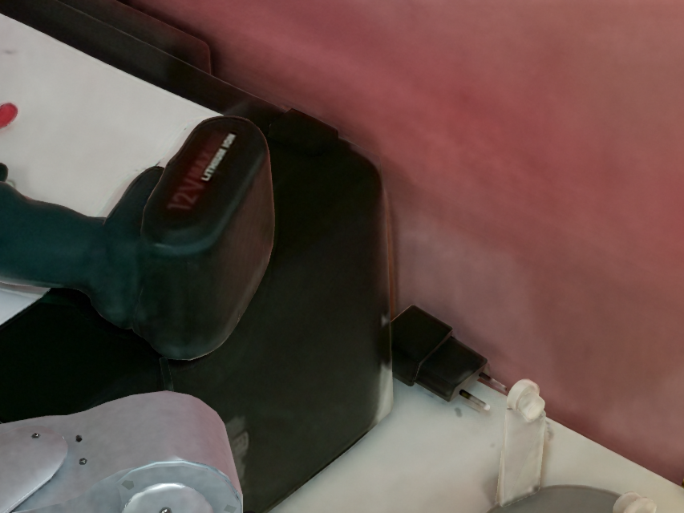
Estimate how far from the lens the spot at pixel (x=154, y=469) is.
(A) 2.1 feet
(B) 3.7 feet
(B)
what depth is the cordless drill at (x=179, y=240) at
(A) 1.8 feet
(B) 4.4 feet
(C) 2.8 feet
(B)
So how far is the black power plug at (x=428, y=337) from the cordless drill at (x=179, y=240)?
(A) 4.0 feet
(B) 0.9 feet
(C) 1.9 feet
(B)
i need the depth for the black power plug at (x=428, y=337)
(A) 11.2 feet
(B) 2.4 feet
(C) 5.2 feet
(C)
